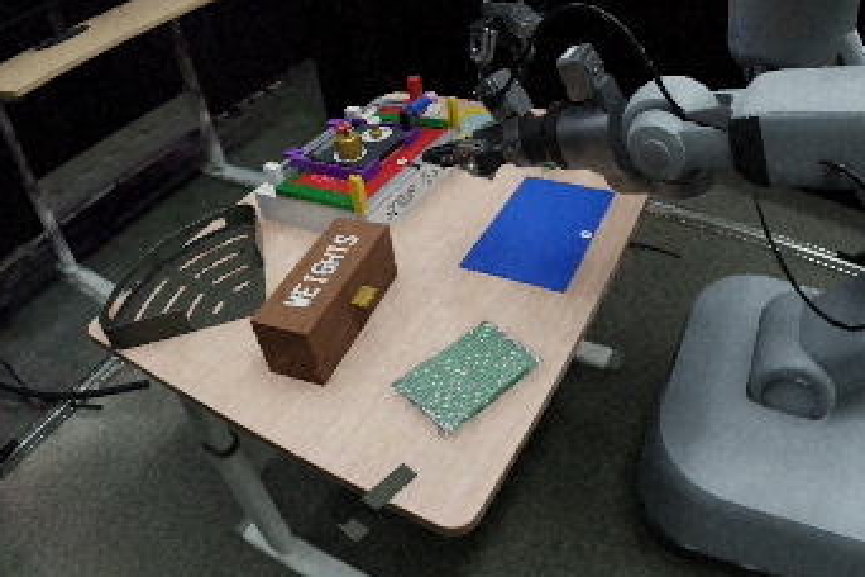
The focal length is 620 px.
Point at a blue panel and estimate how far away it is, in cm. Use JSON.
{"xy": [532, 226], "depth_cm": 80.5}
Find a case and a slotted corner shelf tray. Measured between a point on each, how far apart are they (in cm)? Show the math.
Case: at (314, 335), depth: about 61.3 cm
Slotted corner shelf tray: at (168, 327), depth: about 74.1 cm
Offset in the image plane: about 20.1 cm
Depth offset = 74.1 - 61.3 = 12.8 cm
Distance = sqrt(offset in the image plane^2 + depth offset^2) = sqrt(20.1^2 + 12.8^2) = 23.8 cm
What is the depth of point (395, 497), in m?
0.53
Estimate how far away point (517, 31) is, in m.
0.77
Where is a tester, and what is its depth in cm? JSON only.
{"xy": [289, 206], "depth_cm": 87.7}
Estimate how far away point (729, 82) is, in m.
1.54
